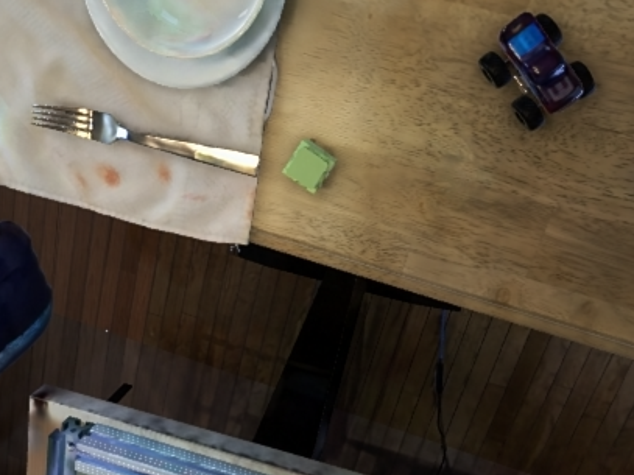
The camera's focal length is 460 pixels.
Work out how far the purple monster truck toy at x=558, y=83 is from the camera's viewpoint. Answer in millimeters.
305
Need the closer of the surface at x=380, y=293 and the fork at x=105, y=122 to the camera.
fork at x=105, y=122
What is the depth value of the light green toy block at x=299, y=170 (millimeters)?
371
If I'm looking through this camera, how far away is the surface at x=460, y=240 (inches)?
15.3
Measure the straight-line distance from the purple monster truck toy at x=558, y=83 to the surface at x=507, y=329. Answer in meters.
1.174
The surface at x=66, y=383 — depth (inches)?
66.7
